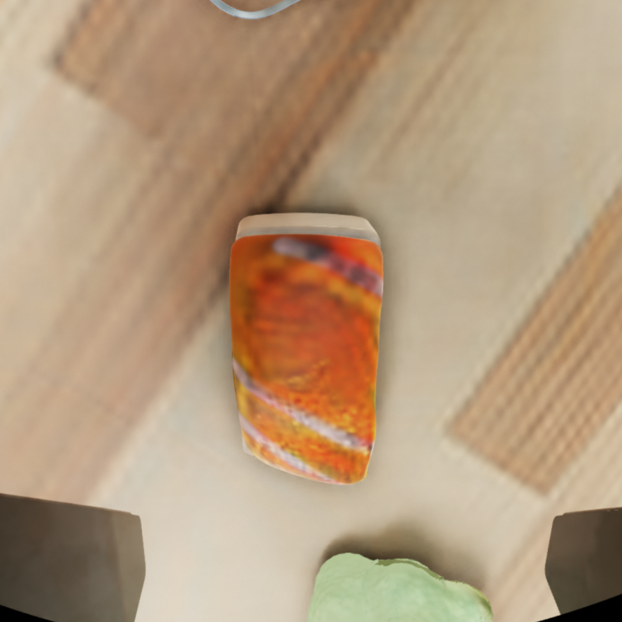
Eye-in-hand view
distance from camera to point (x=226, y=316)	172 mm
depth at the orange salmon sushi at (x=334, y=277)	144 mm
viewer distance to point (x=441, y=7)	164 mm
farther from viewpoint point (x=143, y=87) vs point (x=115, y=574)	point (x=143, y=87)
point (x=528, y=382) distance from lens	178 mm
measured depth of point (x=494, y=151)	170 mm
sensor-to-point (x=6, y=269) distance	169 mm
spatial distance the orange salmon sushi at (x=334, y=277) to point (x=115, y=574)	68 mm
